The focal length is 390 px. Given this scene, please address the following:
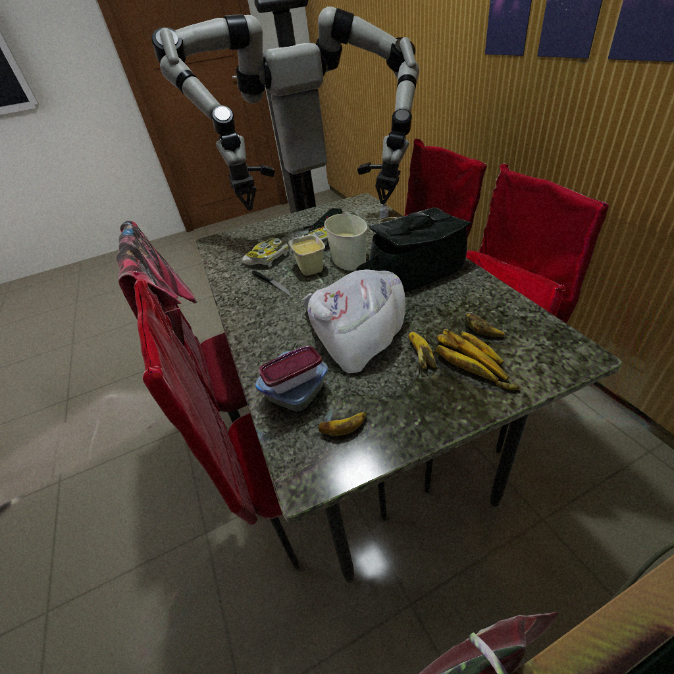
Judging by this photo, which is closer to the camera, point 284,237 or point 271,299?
point 271,299

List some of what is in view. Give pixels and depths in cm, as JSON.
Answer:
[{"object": "pink printed cloth", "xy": [158, 276], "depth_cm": 111.1}, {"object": "white plastic shopping bag", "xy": [363, 295], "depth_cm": 86.6}, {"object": "red chair cover", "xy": [167, 367], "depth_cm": 71.0}, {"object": "black lunch bag", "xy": [429, 260], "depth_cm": 104.4}]

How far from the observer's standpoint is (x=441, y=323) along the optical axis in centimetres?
95.3

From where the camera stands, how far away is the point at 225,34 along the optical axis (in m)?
1.221

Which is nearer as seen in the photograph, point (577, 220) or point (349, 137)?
point (577, 220)

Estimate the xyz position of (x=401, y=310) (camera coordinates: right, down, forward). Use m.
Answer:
(0.153, -0.063, 0.925)

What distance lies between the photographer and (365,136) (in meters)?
2.722

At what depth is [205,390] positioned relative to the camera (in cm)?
107.5

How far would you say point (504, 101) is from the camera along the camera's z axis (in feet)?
5.081

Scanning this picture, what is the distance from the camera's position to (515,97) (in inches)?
58.86

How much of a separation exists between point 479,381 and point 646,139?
95.8cm

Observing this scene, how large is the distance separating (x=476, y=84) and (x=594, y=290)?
0.983 m

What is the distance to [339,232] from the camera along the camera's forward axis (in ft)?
4.180

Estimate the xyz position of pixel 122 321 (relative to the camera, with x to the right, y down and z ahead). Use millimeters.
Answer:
(-1334, -96, 2435)

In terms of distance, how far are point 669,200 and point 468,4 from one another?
3.619ft

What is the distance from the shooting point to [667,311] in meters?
1.245

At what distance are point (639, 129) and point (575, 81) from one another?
0.274 metres

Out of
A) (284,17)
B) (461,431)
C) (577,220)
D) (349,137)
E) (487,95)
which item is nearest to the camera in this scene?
(461,431)
